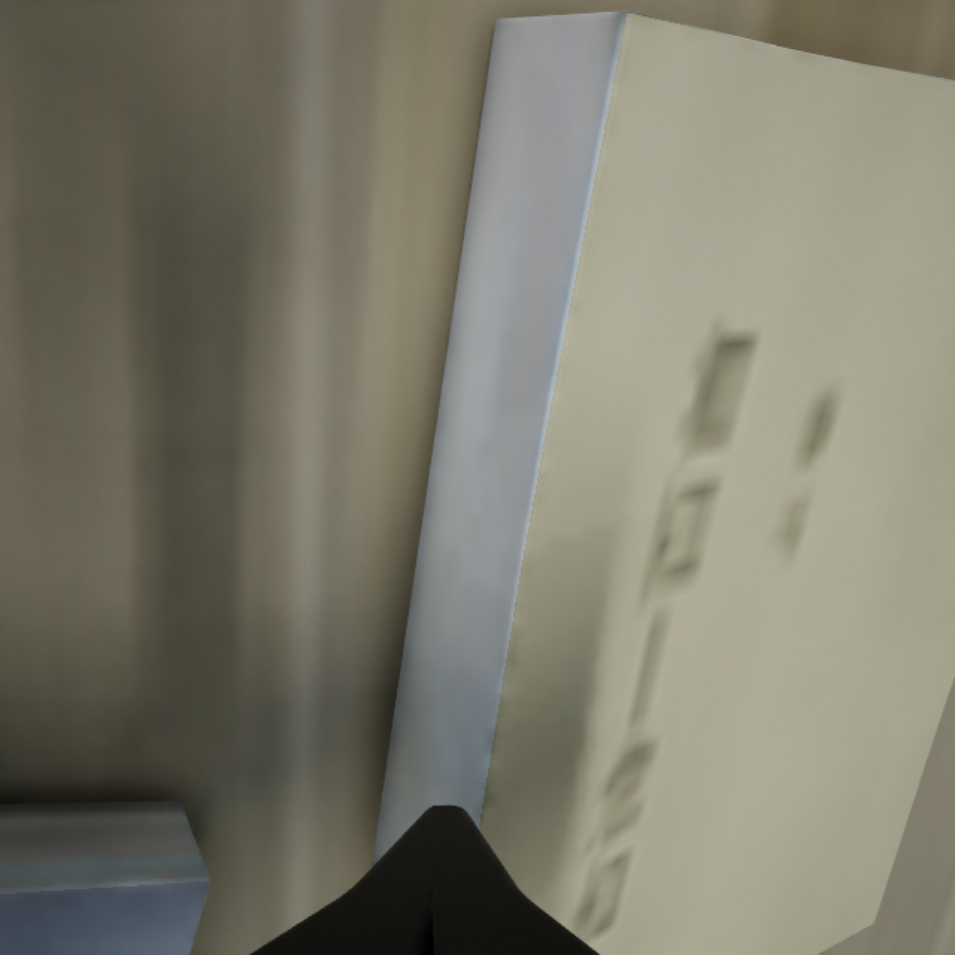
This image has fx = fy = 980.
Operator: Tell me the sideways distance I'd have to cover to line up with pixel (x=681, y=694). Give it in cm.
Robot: 4.0 centimeters to the right to line up with pixel (x=681, y=694).
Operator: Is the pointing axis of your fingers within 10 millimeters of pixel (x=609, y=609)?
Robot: No.
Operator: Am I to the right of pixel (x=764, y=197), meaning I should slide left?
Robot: No.
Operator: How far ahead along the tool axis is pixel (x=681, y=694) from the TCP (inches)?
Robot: 2.3 inches in the pointing direction.
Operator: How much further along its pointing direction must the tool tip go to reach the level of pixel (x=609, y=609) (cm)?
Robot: 3.9 centimeters forward.
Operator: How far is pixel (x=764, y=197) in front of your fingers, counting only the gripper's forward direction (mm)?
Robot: Close to 45 millimeters.
